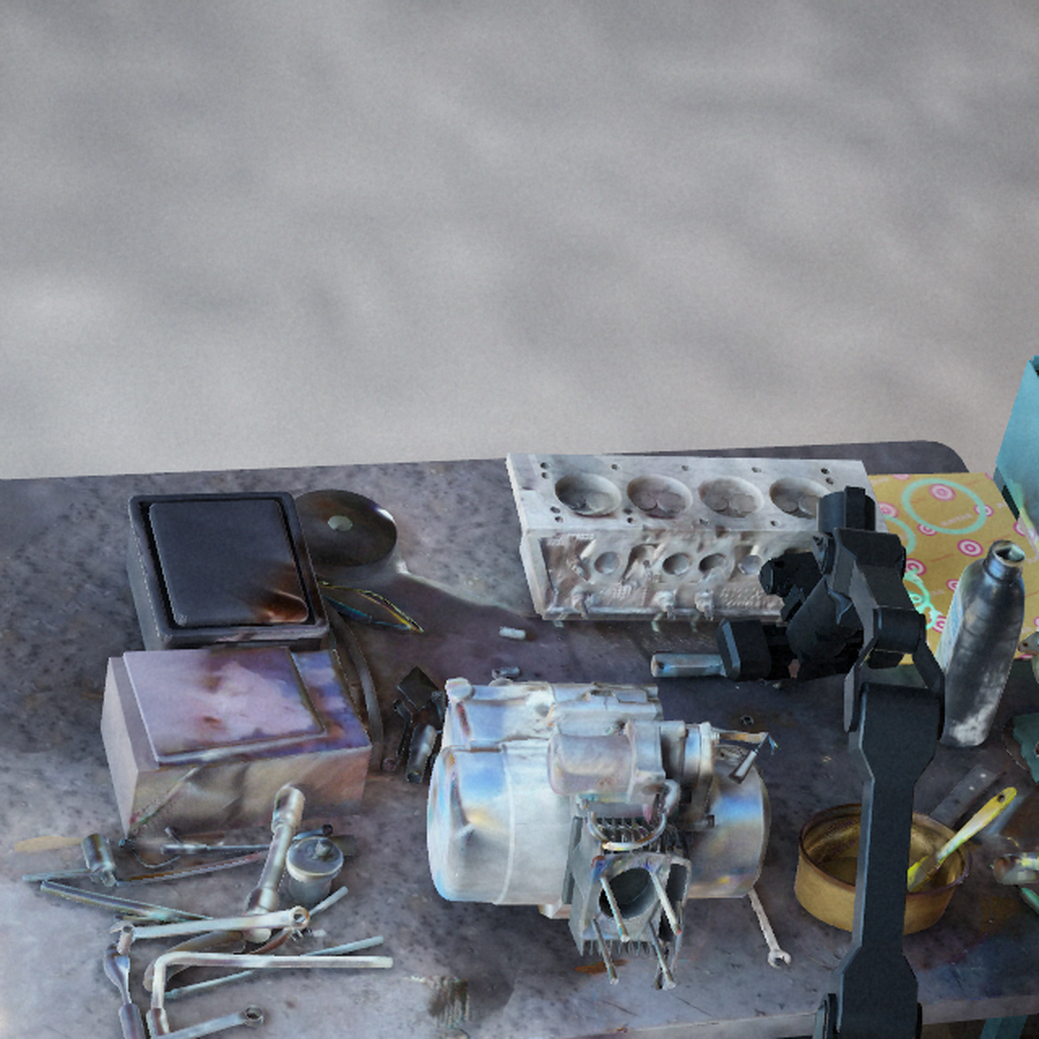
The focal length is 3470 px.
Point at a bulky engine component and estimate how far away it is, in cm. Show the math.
Location: (512, 784)
Edge pixels: (427, 808), (765, 850)
Size in pixels = √((765 - 427)² + (850 - 808)²) = 341 px
Physical size ≈ 30.7 cm
Distance = focal length · physical size / size in pixels = 3470 · 30.7 / 341 = 312.4 cm
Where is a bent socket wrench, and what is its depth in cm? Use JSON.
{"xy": [223, 960], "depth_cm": 305.0}
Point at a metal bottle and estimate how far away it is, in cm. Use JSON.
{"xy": [987, 583], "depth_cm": 336.5}
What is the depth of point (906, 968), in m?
3.00
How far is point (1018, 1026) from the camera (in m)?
3.89
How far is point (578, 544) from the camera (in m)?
3.46
